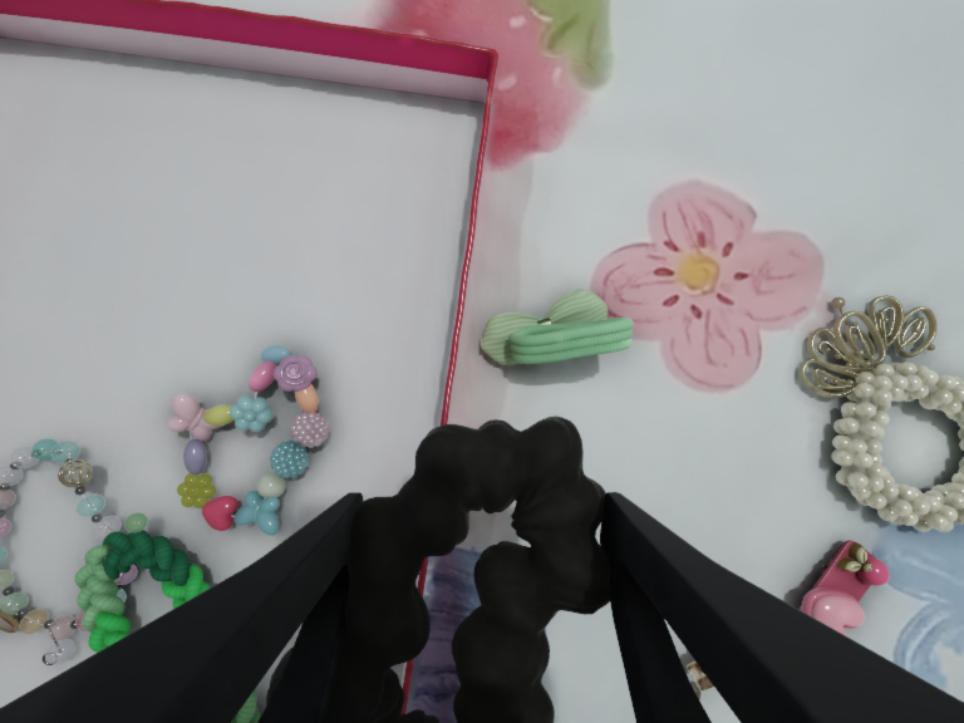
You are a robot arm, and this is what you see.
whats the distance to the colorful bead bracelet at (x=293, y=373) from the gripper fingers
98 millimeters in a straight line.
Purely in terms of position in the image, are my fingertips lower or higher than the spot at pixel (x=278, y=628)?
The fingertips are higher in the image.
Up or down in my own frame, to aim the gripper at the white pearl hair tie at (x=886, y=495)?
Move the gripper down.
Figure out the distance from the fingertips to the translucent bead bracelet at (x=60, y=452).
Estimated at 162 millimeters.
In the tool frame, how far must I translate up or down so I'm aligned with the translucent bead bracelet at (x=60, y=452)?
Move 24 millimeters down.
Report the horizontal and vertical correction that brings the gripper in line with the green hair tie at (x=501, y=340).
Go 7 millimeters right and 8 millimeters up.
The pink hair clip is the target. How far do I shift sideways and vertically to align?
Correction is 129 millimeters right and 61 millimeters down.
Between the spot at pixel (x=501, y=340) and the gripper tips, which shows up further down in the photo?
The gripper tips are further down in the photo.
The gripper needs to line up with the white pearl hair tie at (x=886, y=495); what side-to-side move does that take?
Something like 143 millimeters right.
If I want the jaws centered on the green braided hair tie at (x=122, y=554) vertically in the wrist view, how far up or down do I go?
Offset is 51 millimeters down.
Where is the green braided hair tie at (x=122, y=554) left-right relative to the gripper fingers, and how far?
From here, 122 millimeters left.
